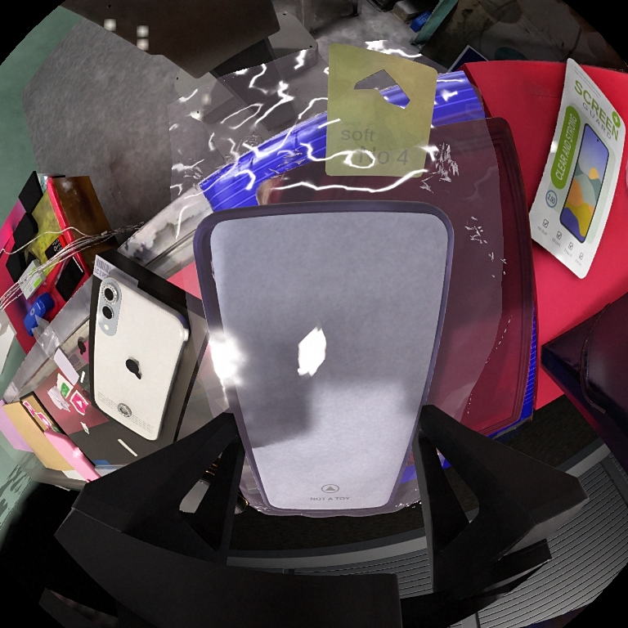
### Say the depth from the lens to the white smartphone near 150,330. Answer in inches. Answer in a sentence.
The white smartphone near 150,330 appears at a camera distance of 6.1 in.

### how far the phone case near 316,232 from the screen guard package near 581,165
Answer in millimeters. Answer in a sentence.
The Euclidean distance from the phone case near 316,232 to the screen guard package near 581,165 measures 212 mm.

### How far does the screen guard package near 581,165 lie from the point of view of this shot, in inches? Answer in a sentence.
Looking through the camera, the screen guard package near 581,165 is about 4.3 in away.

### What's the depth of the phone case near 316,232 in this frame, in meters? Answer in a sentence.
The range from the camera to the phone case near 316,232 is 0.070 m.

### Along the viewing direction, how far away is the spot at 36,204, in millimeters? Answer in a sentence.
The distance from the camera to the spot at 36,204 is 521 mm.

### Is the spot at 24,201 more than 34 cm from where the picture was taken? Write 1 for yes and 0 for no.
1

